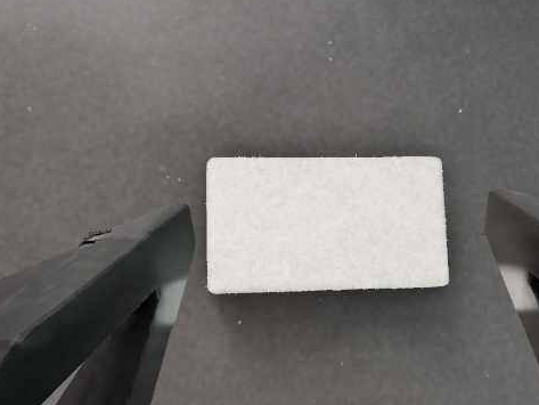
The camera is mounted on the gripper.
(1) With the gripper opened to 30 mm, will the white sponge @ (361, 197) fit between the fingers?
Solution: Nope.
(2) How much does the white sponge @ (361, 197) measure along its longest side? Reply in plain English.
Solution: The longest measurement of the white sponge @ (361, 197) is around 105 mm.
